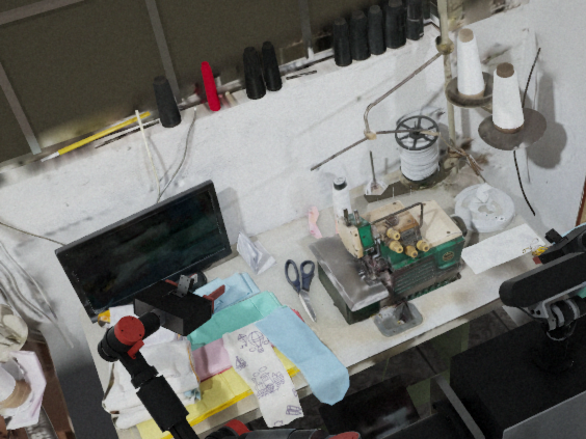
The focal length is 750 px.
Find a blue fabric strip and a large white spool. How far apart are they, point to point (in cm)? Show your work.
Blue fabric strip: at (334, 375), depth ≈ 175.1 cm
Large white spool: at (411, 157), depth ≈ 200.3 cm
Offset across the image ≈ 58.0 cm
Depth offset = 200.3 − 175.1 = 25.2 cm
Total distance = √(offset across the image² + depth offset²) = √(58.0² + 25.2²) = 63.2 cm
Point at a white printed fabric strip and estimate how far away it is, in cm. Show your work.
Location: (260, 361)
Edges: (236, 330), (290, 421)
Span in the image = √((290 − 236)² + (421 − 330)²) = 106 px
Physical span ≈ 26.1 cm
Depth = focal length × physical span ÷ span in the image = 750 × 26.1 ÷ 106 = 184.7 cm
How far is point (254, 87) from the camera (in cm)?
178.5
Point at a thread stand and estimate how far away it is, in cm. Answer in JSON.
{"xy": [487, 131], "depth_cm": 180.5}
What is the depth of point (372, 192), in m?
2.099
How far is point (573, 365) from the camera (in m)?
1.224
